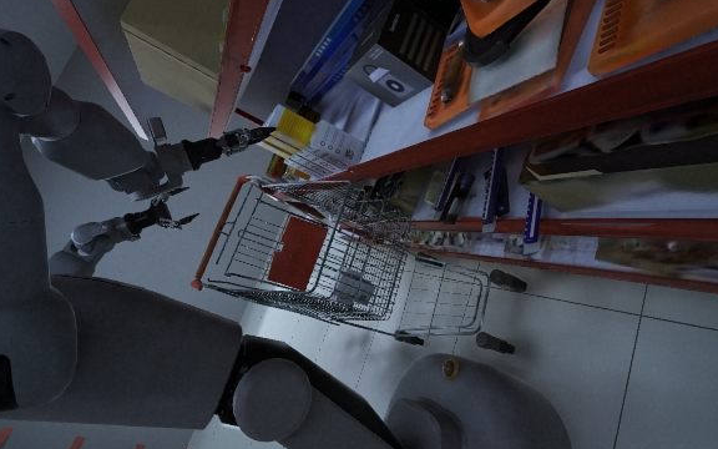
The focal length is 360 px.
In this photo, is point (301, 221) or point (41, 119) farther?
point (301, 221)

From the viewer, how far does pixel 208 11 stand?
93.6cm

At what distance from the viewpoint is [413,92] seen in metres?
0.720

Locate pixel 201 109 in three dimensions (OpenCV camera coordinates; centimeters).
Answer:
(-55.1, -40.6, 128.8)

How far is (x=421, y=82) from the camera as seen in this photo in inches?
26.65

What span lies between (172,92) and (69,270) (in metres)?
0.628

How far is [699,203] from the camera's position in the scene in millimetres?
490

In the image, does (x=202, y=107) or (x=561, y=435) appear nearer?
(x=561, y=435)

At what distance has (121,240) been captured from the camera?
3.587ft

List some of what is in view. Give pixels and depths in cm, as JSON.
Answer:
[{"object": "purple strip", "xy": [491, 220], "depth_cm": 81.4}, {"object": "wire shopping cart", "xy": [296, 265], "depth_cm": 135.8}]

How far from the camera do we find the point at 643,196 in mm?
528

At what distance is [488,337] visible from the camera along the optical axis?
1.105 meters

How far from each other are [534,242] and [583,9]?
43.1cm

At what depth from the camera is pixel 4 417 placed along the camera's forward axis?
544 mm

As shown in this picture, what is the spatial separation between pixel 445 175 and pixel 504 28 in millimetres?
685

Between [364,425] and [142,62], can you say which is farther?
[142,62]

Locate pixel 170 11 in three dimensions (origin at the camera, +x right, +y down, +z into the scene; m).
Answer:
(-0.462, -0.523, 0.901)

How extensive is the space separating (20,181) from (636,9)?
0.651 m
